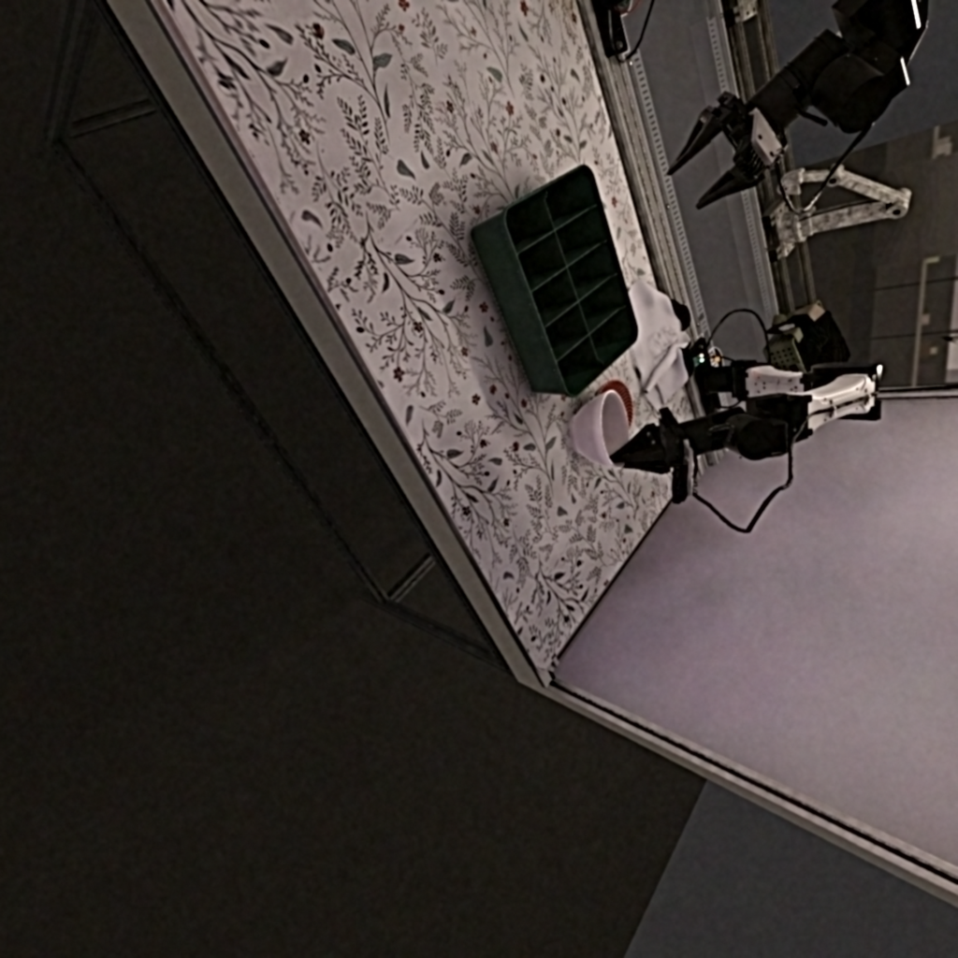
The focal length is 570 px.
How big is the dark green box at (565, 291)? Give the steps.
Real span ≈ 30.9 cm
Opposite edges: (527, 193), (599, 375)
Span in the image = √((599 − 527)² + (375 − 193)²) = 196 px
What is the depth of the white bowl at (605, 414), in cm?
84.3
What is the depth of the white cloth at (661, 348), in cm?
122.3
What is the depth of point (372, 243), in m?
0.749
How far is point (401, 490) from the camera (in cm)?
94.8
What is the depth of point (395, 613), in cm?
147.6
